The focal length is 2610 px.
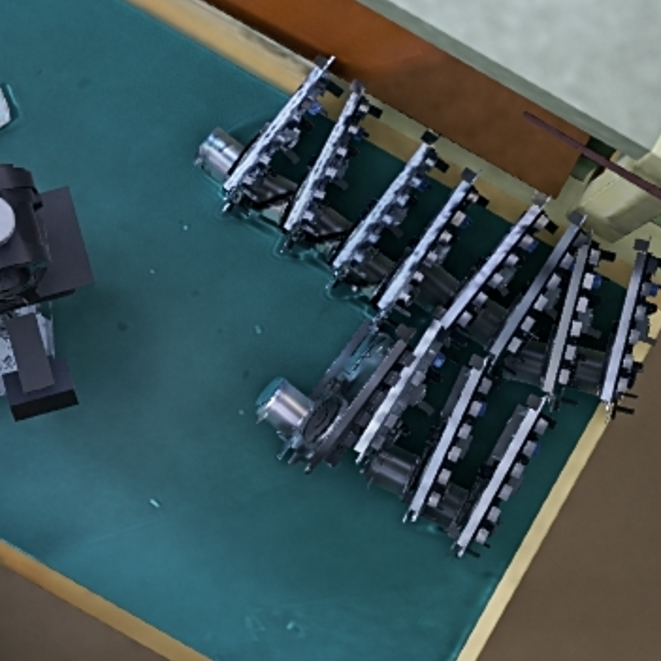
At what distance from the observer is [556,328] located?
5.869 ft

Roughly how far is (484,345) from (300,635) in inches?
9.50

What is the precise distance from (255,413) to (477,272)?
0.630ft

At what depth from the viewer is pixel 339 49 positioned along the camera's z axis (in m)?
1.86

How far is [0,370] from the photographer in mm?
1784

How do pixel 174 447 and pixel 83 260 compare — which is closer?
pixel 83 260

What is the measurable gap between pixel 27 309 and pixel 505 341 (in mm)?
328

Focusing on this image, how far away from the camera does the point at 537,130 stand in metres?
1.86

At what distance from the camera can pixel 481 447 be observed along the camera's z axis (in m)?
1.85

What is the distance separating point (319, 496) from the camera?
184.2 cm

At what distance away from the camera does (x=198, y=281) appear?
1.85 m

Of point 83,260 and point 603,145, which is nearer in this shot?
point 83,260

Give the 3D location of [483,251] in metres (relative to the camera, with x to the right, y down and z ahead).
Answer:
(0.109, -0.056, 1.861)

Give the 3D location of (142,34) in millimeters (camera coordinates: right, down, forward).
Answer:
(-134, -210, 1857)

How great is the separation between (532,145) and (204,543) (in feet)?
1.20

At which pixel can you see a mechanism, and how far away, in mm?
[501,467], 1766 mm

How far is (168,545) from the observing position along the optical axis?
1.83 meters

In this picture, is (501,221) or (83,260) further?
(501,221)
